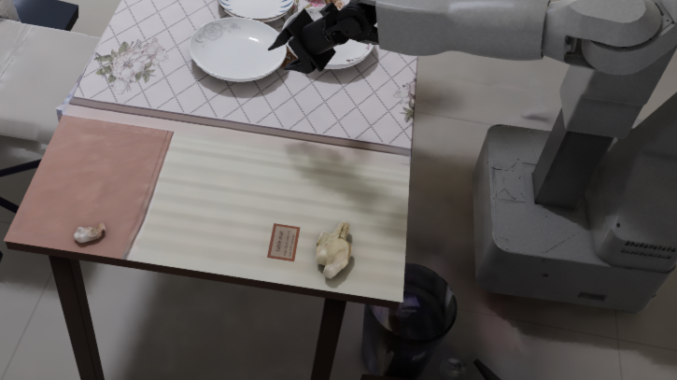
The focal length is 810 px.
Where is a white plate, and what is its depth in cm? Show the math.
Position in the image: (234, 54)
Endpoints: (188, 49), (286, 49)
Span in pixels = 286 − 188 = 98 px
Real span ≈ 21.0 cm
Distance from the camera = focal length × real span / span in pixels = 810 × 21.0 / 98 = 173.6 cm
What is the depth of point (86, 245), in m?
1.408
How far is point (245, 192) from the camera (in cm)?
152.1
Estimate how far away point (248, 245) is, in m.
1.442
